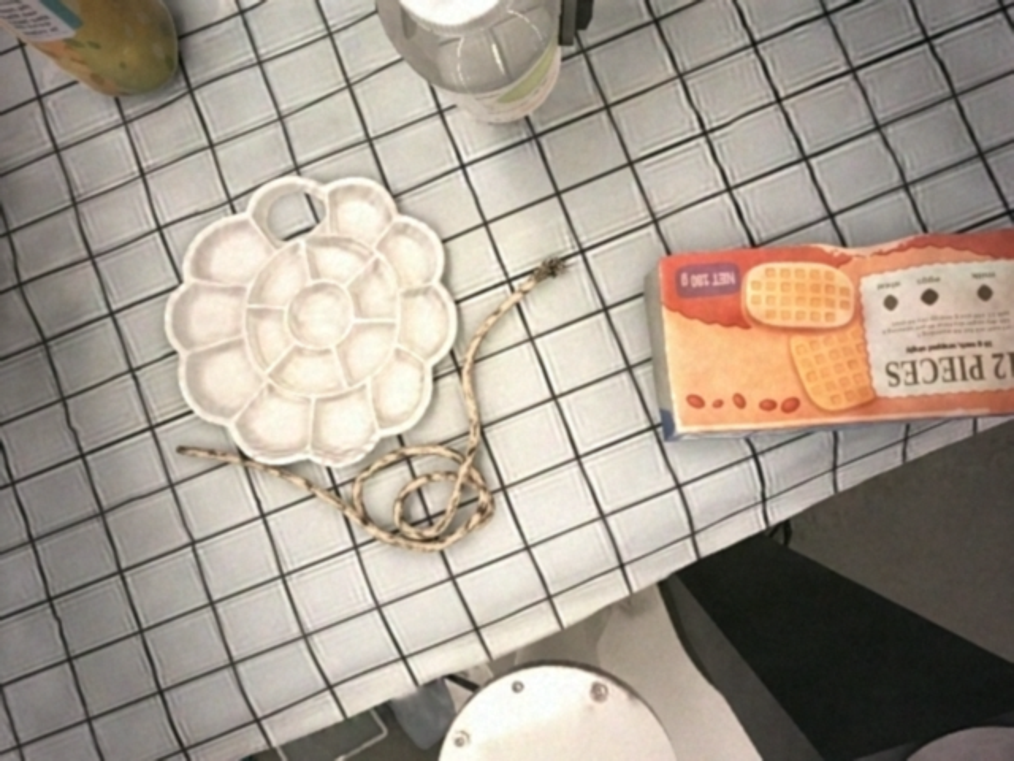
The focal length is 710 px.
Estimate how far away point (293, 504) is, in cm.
43.5
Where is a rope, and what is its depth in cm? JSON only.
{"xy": [484, 328], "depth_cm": 42.6}
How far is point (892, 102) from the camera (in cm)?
42.5
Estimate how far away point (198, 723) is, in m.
0.432
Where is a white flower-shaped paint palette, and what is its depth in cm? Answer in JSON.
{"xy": [336, 381], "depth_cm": 43.7}
